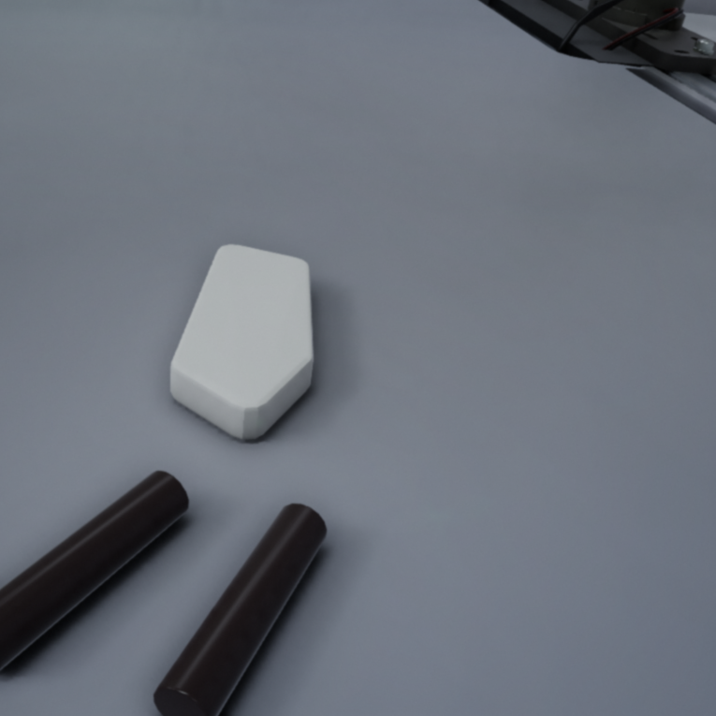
In this image, the depth of the spot at (194, 620) is roughly six inches.
The estimated depth of the spot at (413, 109) from the camera is fifteen inches.
The actual distance between the spot at (12, 631) and the spot at (637, 484) is close to five inches.
The estimated depth of the spot at (697, 299) from the camera is eleven inches.
The distance between the lens and the spot at (365, 388) is eight inches.
